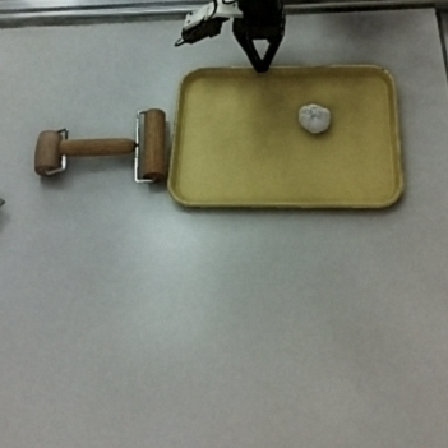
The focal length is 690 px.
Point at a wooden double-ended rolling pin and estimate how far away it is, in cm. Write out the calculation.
Pixel: (49, 144)
Edges: (35, 146), (165, 146)
Size in pixels = 165 − 35 = 130 px
Real size ≈ 17.6 cm
Distance from the camera = focal length × real size / size in pixels = 690 × 17.6 / 130 = 93.4 cm
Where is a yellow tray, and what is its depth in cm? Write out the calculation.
Pixel: (248, 128)
Edges: (172, 136), (399, 136)
Size in pixels = 399 − 172 = 227 px
Real size ≈ 30.9 cm
Distance from the camera = focal length × real size / size in pixels = 690 × 30.9 / 227 = 93.9 cm
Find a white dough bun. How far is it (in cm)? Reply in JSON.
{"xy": [314, 114], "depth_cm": 93.1}
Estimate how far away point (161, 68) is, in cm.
103.6
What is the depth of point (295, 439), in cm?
74.9
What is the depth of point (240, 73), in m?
1.004
